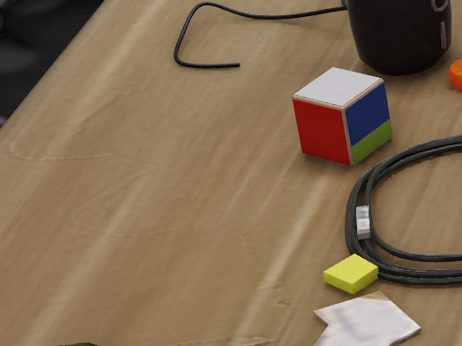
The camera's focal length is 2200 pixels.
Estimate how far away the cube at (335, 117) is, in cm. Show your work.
Real span ≈ 7.6 cm
Opposite edges: (297, 124), (388, 109)
Apparent span = √((388 − 297)² + (124 − 109)²) = 92 px
Distance = focal length × real span ÷ apparent span = 2200 × 7.6 ÷ 92 = 181.7 cm
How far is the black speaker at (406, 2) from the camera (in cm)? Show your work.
Real span ≈ 8.9 cm
Opposite edges: (347, 5), (450, 0)
Apparent span = √((450 − 347)² + (5 − 0)²) = 103 px
Distance = focal length × real span ÷ apparent span = 2200 × 8.9 ÷ 103 = 190.1 cm
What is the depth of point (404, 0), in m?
1.868
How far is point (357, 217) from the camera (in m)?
1.700
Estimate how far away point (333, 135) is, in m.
1.783
